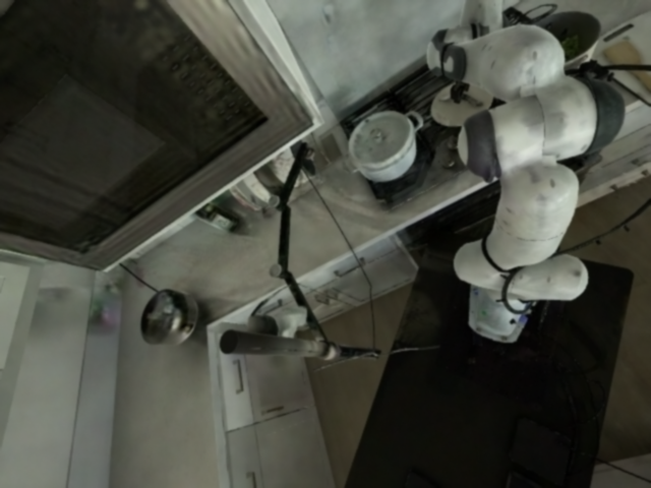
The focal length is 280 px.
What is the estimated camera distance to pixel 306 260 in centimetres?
115.2

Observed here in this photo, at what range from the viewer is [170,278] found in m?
1.53

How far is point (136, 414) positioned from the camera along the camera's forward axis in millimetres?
1301

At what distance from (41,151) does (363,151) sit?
0.83m

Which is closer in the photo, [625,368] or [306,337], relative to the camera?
[625,368]

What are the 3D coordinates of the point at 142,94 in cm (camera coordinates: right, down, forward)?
(-31.4, -25.8, 47.9)

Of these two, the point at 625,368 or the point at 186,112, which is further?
the point at 625,368

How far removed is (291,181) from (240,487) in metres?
1.18

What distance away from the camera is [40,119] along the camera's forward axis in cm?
46.6

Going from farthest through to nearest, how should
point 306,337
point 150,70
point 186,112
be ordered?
point 306,337, point 186,112, point 150,70

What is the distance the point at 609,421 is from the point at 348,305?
1.31 metres

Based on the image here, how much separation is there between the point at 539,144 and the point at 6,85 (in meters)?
0.81

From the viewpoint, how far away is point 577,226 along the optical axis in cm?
154.8

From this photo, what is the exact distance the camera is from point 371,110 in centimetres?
125.4

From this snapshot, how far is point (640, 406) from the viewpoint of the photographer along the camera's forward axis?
122.9cm

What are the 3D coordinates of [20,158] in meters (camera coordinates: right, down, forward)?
(-0.555, -0.157, 0.508)

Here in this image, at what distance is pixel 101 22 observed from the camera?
391 millimetres
